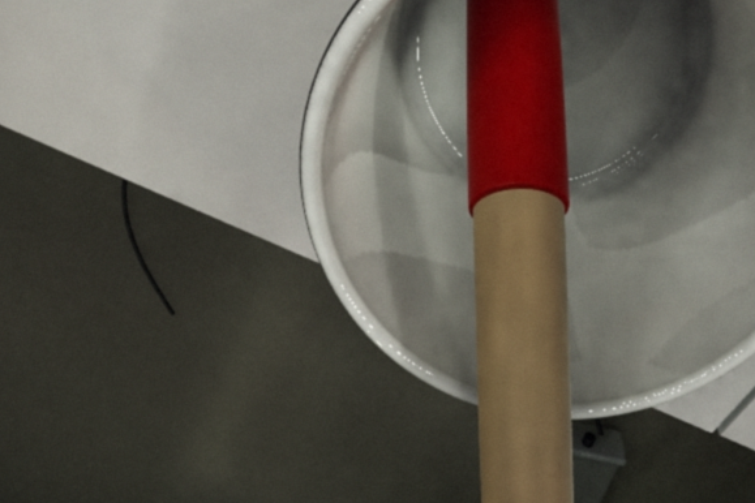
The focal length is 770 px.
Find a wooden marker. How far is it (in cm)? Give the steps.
Pixel: (536, 411)
Opposite edges: (480, 454), (572, 451)
Apparent span = √((572 − 480)² + (454 − 451)²) = 92 px
Real span ≈ 1.3 cm
Depth = focal length × real span ÷ apparent span = 770 × 1.3 ÷ 92 = 10.9 cm
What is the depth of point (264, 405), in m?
1.230
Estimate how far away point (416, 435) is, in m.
1.255
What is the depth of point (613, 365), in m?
0.144
